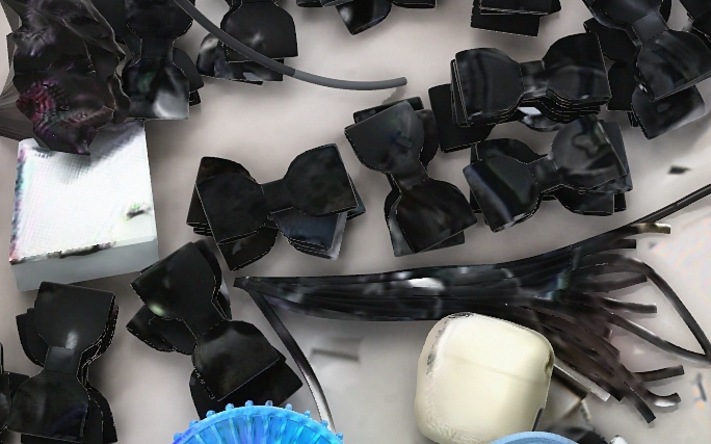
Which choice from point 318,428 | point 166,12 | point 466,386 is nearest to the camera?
point 318,428

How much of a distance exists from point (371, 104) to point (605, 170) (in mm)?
118

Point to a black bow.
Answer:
(582, 150)

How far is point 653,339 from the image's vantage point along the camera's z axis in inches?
31.27

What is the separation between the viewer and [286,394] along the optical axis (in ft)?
2.511

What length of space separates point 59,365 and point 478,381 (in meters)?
0.176

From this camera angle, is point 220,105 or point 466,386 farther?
point 220,105

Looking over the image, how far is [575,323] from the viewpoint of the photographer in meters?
0.801

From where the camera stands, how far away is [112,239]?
2.515 ft

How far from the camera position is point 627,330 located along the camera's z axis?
795 millimetres

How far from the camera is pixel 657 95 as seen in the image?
2.624ft

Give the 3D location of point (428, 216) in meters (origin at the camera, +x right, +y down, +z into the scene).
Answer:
(0.032, -0.002, 0.782)

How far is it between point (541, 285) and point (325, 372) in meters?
0.103

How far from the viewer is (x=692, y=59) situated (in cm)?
80.1

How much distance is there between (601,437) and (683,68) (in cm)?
16.8

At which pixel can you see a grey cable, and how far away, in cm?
[335,83], 80.0 cm

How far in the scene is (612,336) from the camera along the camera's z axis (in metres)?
0.800

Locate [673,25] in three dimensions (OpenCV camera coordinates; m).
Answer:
(0.151, -0.093, 0.852)

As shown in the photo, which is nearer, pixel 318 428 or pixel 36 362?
pixel 318 428
